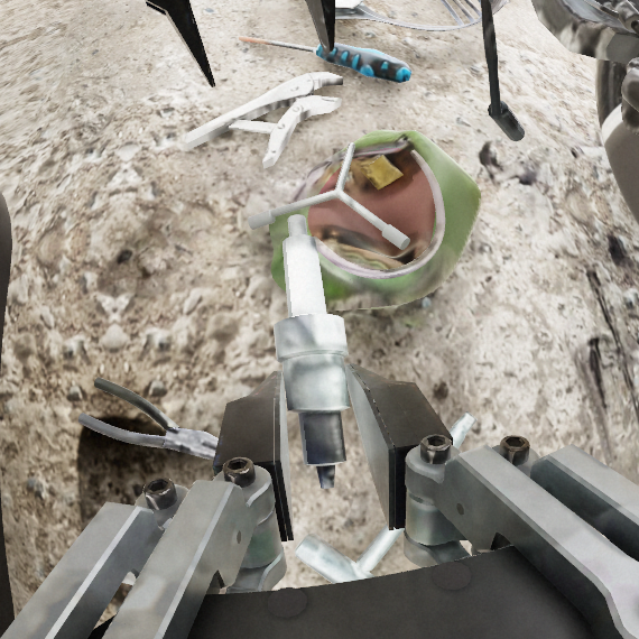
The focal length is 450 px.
> Where along the depth axis is the spark plug near (302,341), counting from the camera?
125 mm
> which one is more distant the silver locking pliers near (302,105) or the needle nose pliers near (207,450)
The silver locking pliers
> Could you work out the distance between the needle nose pliers near (207,450) and the spark plug near (302,341)?
239 mm
> I'm trying to figure out how much farther back the spot at (378,242) is than the spot at (410,509). Any idea?
290 mm
> The spot at (366,376) or the spot at (457,441): which one is farther away from the camera?
The spot at (457,441)
> Quick check: how far is the spot at (457,441) from the silver locking pliers near (302,105)?
350 mm
